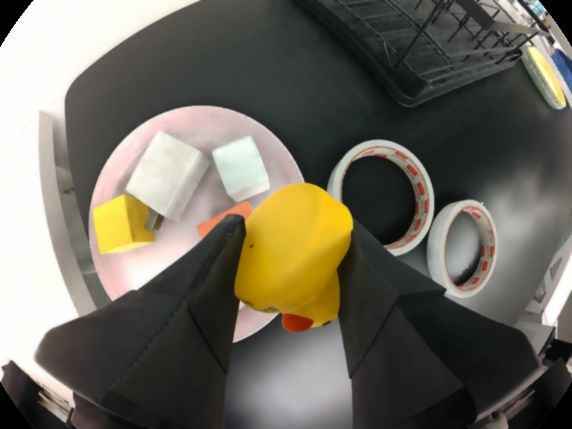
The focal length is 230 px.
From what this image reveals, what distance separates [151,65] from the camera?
180mm

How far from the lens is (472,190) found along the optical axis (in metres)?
0.185

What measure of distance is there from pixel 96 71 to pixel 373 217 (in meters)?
0.361

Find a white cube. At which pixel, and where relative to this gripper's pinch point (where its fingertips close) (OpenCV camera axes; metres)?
(237,173), offset (-0.029, -0.033, 0.051)

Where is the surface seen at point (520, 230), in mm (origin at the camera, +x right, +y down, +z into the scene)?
(312, 21, 187)

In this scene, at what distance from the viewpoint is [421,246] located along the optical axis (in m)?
0.177

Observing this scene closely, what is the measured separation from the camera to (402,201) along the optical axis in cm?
17.9

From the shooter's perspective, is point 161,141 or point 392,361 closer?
point 392,361

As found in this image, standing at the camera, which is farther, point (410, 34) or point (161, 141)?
point (410, 34)

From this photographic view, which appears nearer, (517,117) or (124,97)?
(124,97)

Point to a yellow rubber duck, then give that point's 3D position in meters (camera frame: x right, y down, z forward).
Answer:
[290, 261], at (0.001, 0.012, 0.057)

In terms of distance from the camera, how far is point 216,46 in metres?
0.185

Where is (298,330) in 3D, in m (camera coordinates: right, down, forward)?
(0.004, 0.038, 0.069)

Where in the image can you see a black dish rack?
[449, 56]

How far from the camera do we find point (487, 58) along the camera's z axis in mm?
198

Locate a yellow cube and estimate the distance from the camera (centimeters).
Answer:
(128, 225), 12.9 centimeters

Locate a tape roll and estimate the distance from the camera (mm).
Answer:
[427, 200], 161 mm

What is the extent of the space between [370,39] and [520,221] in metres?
0.295

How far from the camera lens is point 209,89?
0.590 ft

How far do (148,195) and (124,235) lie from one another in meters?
0.033

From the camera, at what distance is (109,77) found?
177 mm

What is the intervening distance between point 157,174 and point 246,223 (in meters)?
0.095
